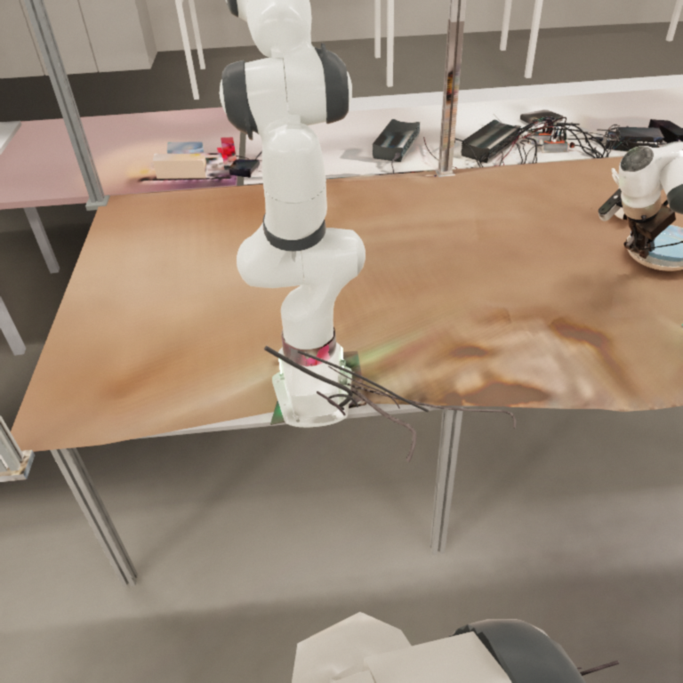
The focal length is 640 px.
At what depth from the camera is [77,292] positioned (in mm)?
1801

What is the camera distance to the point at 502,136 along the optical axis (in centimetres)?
235.8

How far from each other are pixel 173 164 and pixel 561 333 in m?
1.483

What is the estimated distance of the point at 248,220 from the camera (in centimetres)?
205.9

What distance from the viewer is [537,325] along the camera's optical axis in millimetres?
1609

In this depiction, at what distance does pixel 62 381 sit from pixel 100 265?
1.625ft

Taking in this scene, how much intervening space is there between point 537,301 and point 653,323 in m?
0.284

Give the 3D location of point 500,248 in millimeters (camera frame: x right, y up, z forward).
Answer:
(469, 275, 1883)

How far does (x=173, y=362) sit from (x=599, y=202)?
1.433 meters

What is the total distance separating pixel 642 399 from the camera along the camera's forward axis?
1.410 metres

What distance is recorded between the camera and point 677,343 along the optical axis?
154.4 cm

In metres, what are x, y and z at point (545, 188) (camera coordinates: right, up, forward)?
(0.686, 0.512, 2.142)

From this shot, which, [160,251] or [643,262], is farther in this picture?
[160,251]

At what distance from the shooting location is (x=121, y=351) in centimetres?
160.1

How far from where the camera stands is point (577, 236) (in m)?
1.917

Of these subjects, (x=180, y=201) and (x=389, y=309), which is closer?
(x=389, y=309)

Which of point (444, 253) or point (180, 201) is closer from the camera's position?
point (444, 253)
